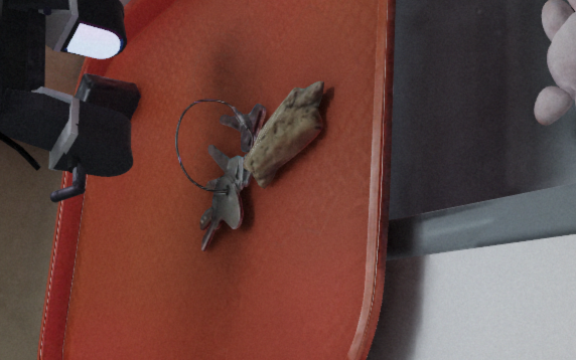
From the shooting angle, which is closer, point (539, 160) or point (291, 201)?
point (539, 160)

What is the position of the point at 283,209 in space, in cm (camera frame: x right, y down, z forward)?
(-0.2, 1.4, 42.2)

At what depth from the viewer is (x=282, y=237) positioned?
41.7cm

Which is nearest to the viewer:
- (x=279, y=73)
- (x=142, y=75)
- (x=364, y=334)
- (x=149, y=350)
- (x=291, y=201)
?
(x=364, y=334)

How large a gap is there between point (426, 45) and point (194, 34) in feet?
0.553

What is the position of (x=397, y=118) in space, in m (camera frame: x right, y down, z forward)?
(0.057, -0.033, 0.458)

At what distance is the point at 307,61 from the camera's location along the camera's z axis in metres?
0.432

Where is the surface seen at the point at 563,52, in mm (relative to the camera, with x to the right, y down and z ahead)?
(109, -51, 346)

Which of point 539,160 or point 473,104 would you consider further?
point 473,104

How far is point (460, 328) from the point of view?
0.312 m

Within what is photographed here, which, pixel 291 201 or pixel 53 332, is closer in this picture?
pixel 291 201

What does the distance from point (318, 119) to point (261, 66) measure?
0.269ft

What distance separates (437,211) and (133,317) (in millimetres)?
277

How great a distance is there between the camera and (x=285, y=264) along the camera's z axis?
410 mm

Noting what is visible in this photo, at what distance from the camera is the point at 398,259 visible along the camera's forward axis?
35.0cm

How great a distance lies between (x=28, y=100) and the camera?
0.410 metres

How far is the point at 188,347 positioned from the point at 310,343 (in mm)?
119

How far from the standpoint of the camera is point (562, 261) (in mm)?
280

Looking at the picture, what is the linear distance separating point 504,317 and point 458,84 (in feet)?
0.552

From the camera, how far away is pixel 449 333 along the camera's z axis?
31.7cm

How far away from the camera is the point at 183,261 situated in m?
0.505

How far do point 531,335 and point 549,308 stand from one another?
1.1 centimetres

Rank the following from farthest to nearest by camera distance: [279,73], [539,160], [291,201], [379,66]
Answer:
[279,73] > [291,201] > [539,160] > [379,66]
